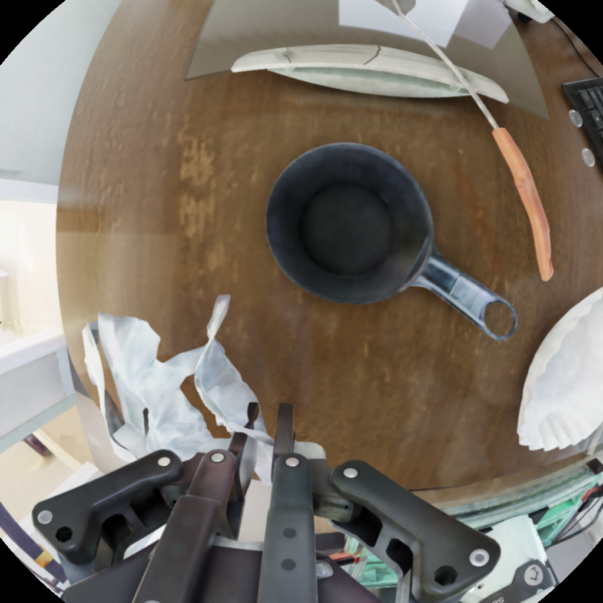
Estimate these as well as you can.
<question>Estimate the distance between the camera and the black small pan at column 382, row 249. Report lengths in mm. Format: JSON</question>
<answer>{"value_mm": 168}</answer>
<question>The black small pan: how far above or below the gripper axis, as the wrist camera sees it in mm? Format: JSON Positive means down.</question>
<answer>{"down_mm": -83}</answer>
<question>Looking at the gripper, is the black small pan off to its left or its right? Format: JSON</question>
<answer>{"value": "right"}</answer>
